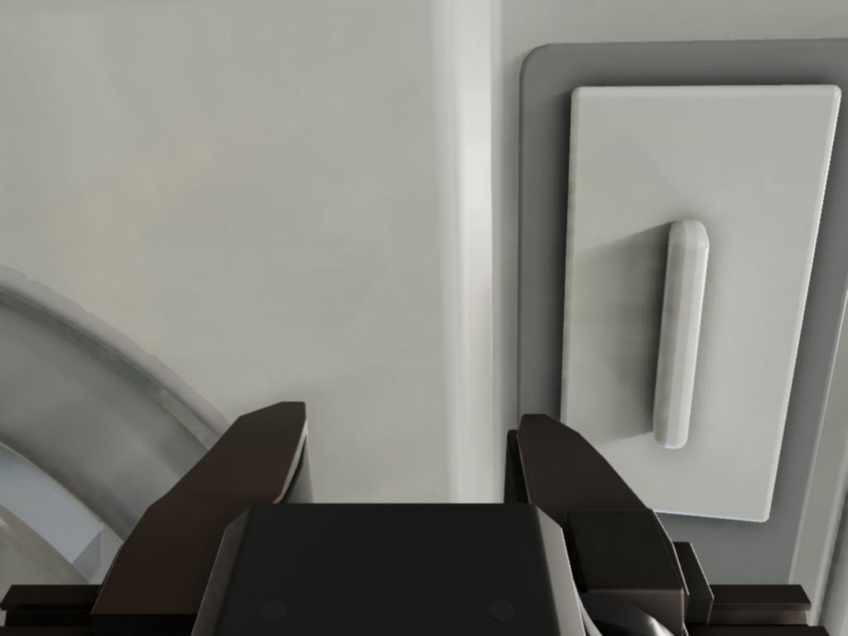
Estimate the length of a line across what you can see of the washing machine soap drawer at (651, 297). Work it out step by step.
True span ≈ 4.9 cm
Edge pixels: (564, 295), (805, 303)
Span in the image = √((805 − 564)² + (303 − 295)²) = 241 px
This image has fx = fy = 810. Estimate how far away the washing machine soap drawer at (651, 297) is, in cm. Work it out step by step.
Depth = focal length × true span ÷ span in the image = 810 × 4.9 ÷ 241 = 16.5 cm
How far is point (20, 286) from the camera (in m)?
0.194
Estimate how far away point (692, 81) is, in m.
0.157
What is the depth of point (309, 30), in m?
0.153
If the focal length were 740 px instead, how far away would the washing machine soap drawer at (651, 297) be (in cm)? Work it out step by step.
Depth = focal length × true span ÷ span in the image = 740 × 4.9 ÷ 241 = 15.0 cm
